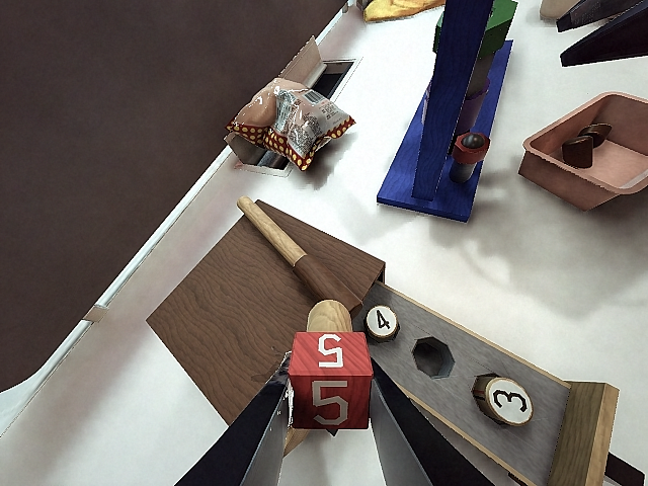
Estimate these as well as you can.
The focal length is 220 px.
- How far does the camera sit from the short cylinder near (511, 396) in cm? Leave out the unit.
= 14.0
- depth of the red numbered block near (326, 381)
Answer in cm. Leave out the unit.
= 7.9
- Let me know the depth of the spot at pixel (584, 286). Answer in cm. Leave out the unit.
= 21.5
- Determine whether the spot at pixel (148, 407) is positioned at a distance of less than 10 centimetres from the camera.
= no
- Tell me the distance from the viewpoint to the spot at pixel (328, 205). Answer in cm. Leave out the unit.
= 33.3
